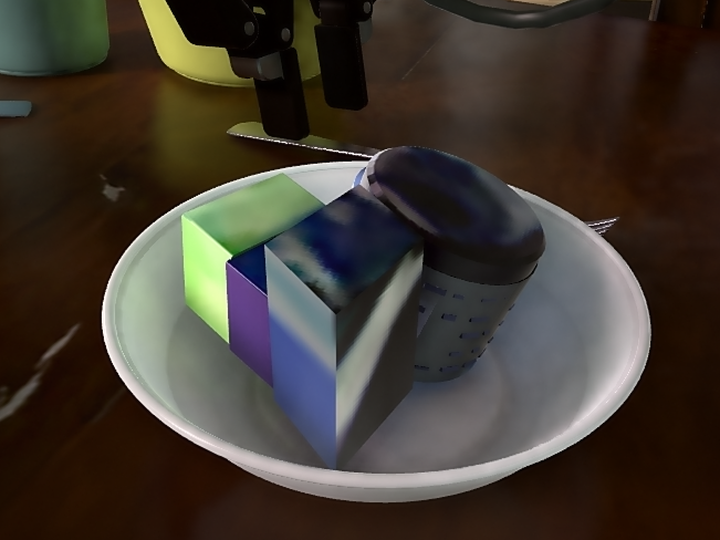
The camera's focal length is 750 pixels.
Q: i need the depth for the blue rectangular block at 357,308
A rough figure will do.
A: 15 cm
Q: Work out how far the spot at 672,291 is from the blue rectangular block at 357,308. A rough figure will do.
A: 16 cm
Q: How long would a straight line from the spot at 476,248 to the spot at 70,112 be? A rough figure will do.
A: 26 cm
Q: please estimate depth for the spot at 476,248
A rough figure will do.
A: 18 cm
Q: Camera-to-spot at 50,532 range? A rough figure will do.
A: 17 cm
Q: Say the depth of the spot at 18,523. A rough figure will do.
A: 18 cm
